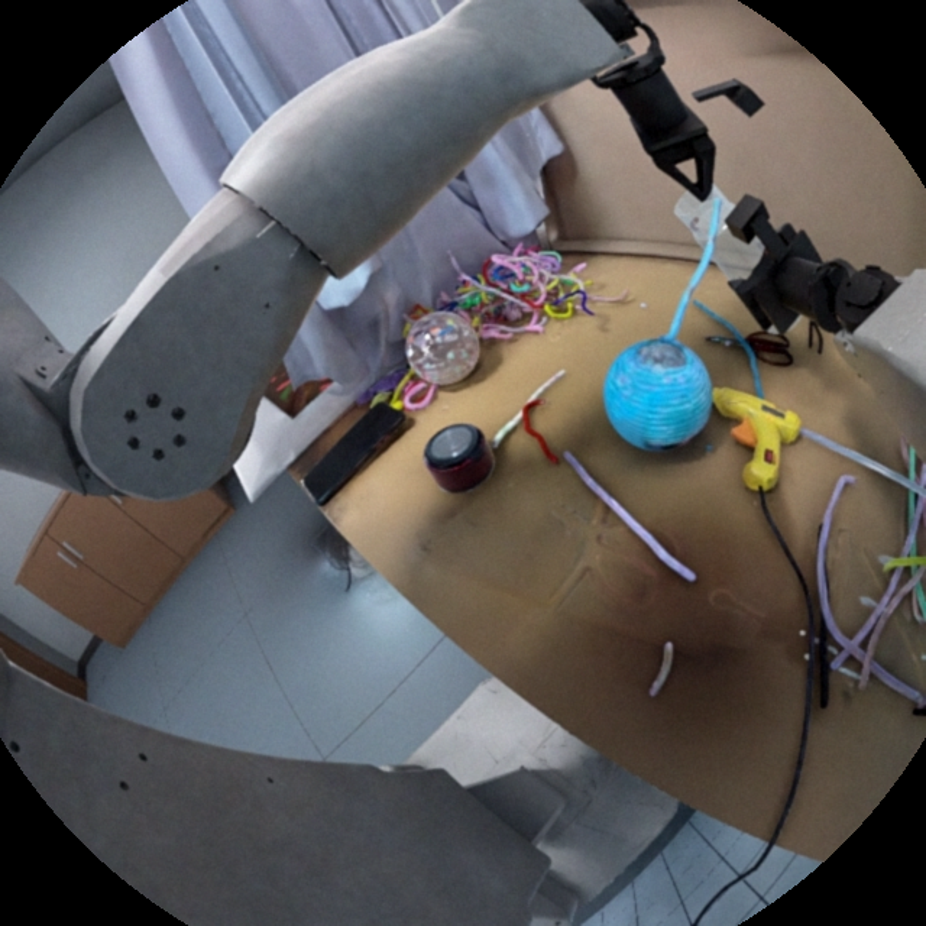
Not the length, the width: how wide is the clear ball at (442, 346)? About 4.0 in.
The light blue wrapped ball at (653, 374) and the clear glue stick at (880, 469): distance? About 10.3 in.
